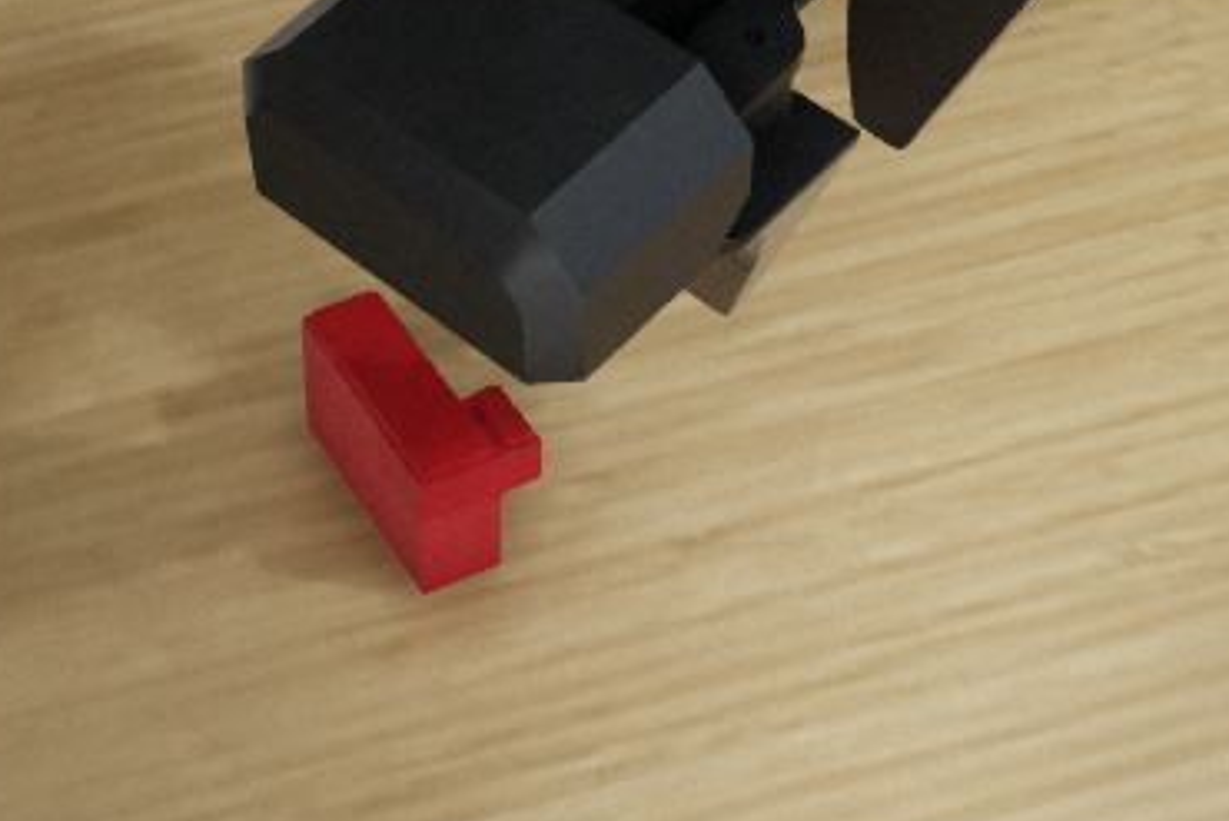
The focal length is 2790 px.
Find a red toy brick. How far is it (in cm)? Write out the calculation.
Location: (406, 460)
Opposite edges: (334, 302), (501, 546)
Apparent size = √((501 - 334)² + (546 - 302)²) = 296 px
True size ≈ 5.4 cm
Distance = focal length · true size / apparent size = 2790 · 5.4 / 296 = 50.9 cm
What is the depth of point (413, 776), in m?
0.479
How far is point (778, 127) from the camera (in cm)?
39.2
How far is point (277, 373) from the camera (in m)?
0.543
